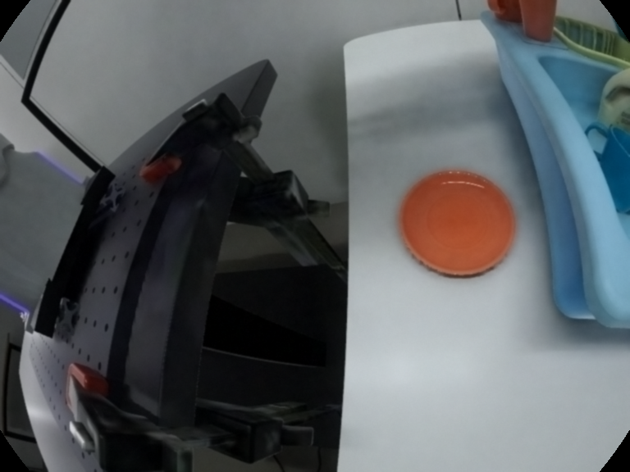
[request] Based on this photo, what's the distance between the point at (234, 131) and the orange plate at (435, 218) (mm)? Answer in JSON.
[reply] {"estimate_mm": 168}
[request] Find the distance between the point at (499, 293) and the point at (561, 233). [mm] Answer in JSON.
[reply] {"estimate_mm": 63}
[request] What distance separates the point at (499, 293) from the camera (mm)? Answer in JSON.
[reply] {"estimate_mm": 149}
